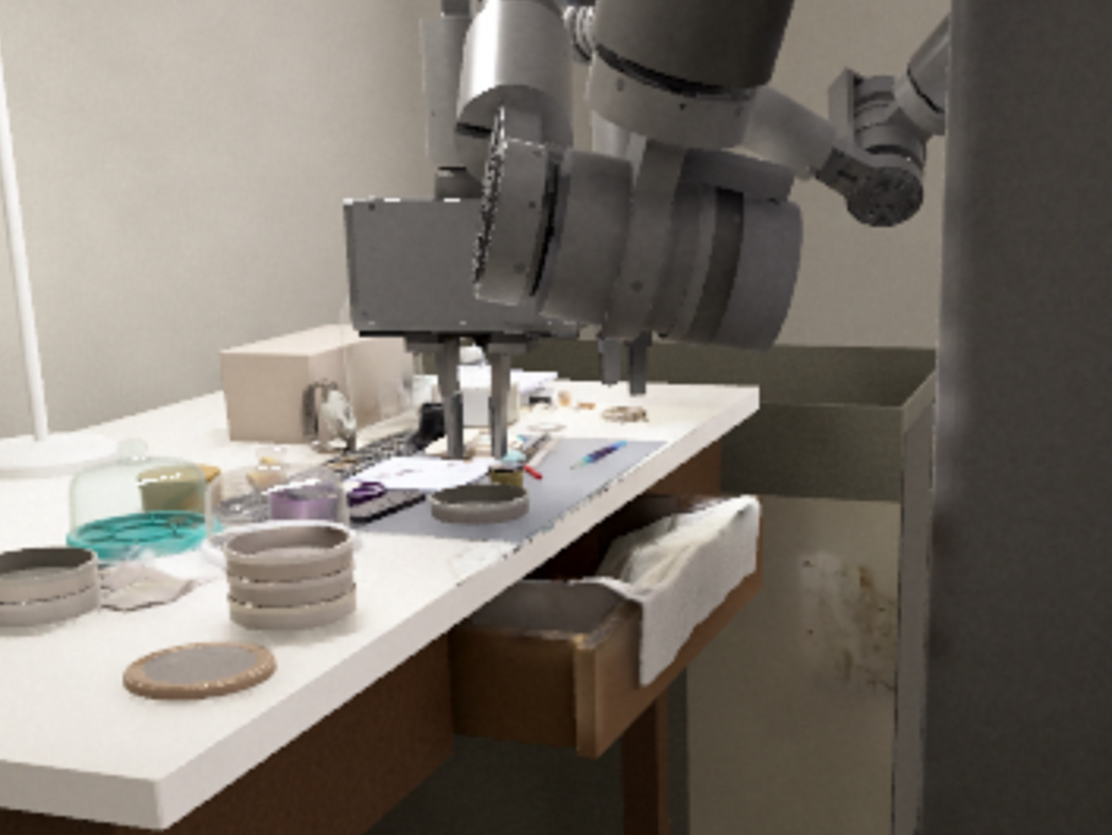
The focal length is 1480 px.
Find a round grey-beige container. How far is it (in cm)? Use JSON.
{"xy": [294, 543], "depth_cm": 82.5}
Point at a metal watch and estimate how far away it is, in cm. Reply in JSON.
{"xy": [335, 404], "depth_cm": 120.4}
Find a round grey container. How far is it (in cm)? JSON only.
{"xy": [36, 584], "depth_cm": 78.3}
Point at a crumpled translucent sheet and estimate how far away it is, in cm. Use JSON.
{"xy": [130, 593], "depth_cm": 82.2}
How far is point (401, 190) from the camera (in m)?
2.291
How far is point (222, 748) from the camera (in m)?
0.636
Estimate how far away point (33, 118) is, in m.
1.522
